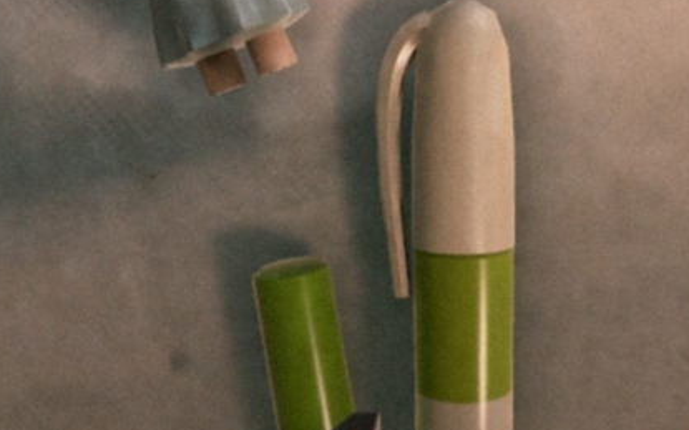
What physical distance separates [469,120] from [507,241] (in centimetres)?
2.1

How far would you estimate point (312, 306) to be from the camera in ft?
0.49

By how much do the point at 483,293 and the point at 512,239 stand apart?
1.0cm

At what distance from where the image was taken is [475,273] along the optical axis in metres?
0.14

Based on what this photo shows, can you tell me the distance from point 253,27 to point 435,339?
0.191ft

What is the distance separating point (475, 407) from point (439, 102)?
0.166 ft

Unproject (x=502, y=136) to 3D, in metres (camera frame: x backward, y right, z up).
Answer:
(-0.140, 0.025, 0.013)

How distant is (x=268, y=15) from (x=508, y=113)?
0.136ft

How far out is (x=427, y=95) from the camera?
0.462ft

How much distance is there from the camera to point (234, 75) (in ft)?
0.47

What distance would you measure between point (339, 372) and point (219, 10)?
0.06 meters

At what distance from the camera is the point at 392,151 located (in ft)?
0.48

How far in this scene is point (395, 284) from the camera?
15.1 centimetres

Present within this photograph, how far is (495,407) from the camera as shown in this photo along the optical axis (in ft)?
0.48

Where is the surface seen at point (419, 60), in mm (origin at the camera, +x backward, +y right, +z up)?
(-143, 12, 25)

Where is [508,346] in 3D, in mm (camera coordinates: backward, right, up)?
(-148, 28, -22)

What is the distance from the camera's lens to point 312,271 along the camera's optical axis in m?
0.15

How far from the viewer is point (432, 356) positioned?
147 mm
